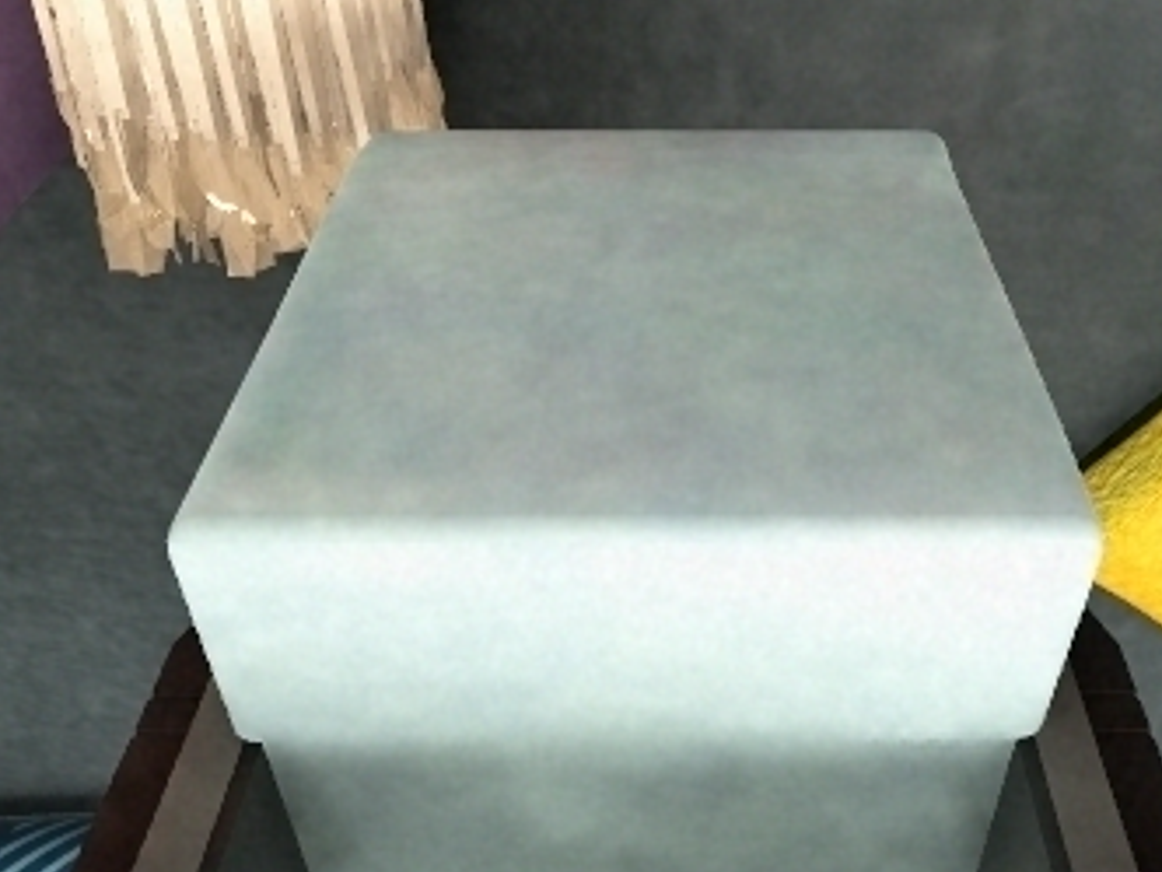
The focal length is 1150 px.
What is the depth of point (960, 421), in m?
0.094
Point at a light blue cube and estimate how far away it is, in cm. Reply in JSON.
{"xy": [827, 499], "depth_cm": 8.7}
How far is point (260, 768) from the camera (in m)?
0.097
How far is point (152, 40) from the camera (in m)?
0.180
